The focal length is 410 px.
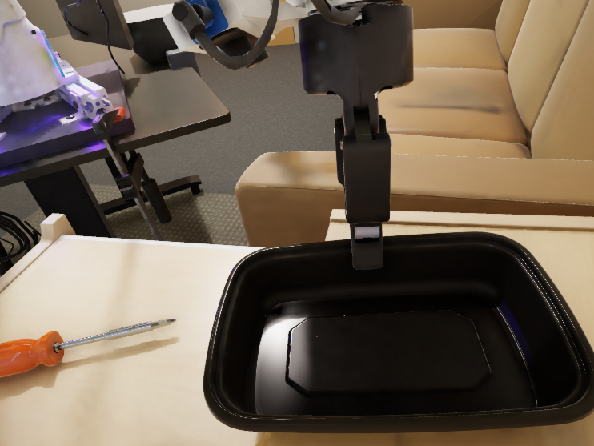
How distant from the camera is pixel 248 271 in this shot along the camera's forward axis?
31.8 cm

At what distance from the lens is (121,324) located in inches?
15.42

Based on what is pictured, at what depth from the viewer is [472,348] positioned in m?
0.276

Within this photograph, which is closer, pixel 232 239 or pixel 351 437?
pixel 351 437

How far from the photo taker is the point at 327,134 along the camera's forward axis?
2.254m

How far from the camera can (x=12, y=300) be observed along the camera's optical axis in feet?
1.440

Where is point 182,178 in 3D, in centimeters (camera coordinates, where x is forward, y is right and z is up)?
(190.4, -53.1, 20.5)

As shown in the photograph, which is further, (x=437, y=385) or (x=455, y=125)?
(x=455, y=125)

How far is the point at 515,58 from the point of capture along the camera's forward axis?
1333 millimetres

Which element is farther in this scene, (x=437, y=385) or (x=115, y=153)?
(x=115, y=153)

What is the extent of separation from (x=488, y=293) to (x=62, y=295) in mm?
418

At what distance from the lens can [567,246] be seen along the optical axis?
0.346m

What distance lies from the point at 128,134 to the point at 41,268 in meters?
0.268

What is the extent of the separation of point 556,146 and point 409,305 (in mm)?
723

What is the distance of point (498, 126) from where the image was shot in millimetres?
1156

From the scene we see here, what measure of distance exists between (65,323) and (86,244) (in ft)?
0.421

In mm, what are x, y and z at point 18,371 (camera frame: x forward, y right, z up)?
(352, -239, -128)
